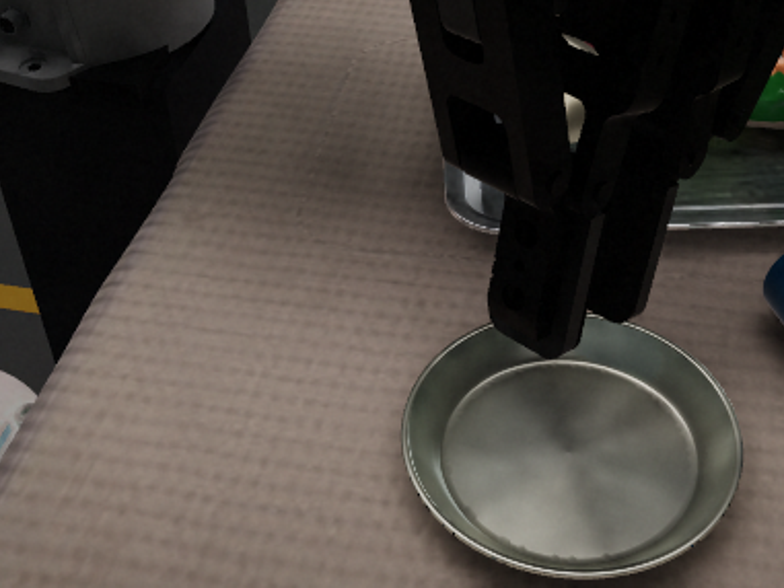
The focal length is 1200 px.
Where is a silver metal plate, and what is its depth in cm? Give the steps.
Position in the image: (610, 457)
Edge pixels: (405, 465), (740, 430)
Apparent size = √((740 - 405)² + (465 - 430)²) = 337 px
Physical size ≈ 13.9 cm
Distance from the camera = focal length · physical size / apparent size = 1200 · 13.9 / 337 = 49.5 cm
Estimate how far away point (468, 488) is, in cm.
49.5
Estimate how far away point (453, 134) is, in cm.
23.7
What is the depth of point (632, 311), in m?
0.287
